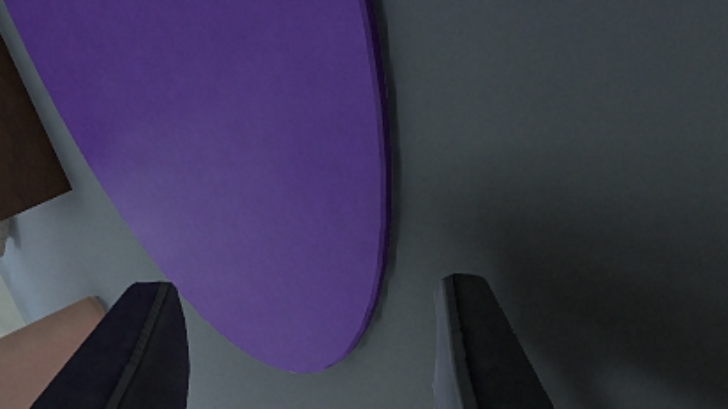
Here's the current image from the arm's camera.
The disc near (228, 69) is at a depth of 13.5 cm.
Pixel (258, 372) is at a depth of 20.8 cm.
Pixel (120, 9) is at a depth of 16.6 cm.
